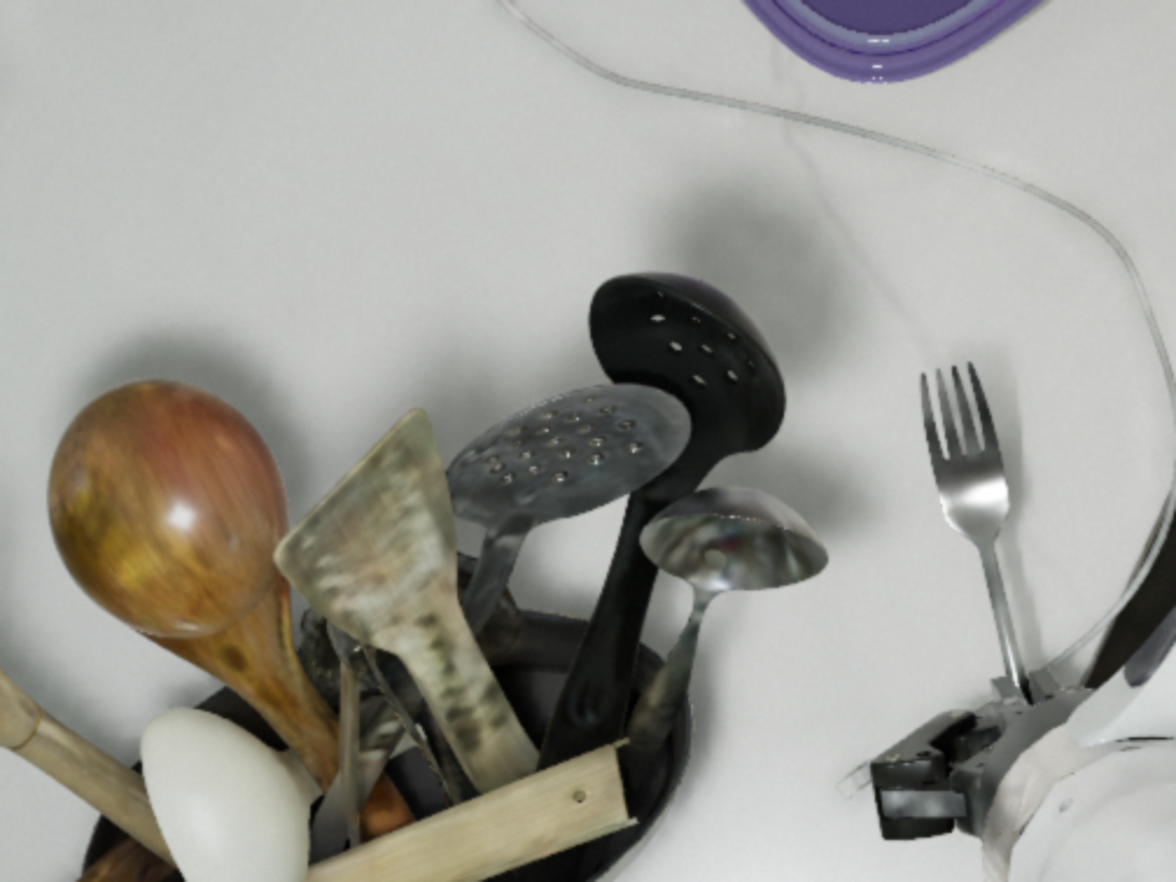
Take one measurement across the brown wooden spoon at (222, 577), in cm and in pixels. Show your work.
True size ≈ 6.4 cm
Opposite edges: (164, 648), (286, 499)
Size in the image = sqrt((286 - 164)^2 + (648 - 499)^2) = 193 px
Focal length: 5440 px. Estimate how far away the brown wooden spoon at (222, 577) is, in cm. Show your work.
Depth = focal length * true size / size in the image = 5440 * 6.4 / 193 = 180.4 cm
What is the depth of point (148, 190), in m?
1.972
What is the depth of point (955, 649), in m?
1.942
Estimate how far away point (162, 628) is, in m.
1.758
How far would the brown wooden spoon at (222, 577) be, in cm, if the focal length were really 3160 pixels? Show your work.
Depth = focal length * true size / size in the image = 3160 * 6.4 / 193 = 104.8 cm
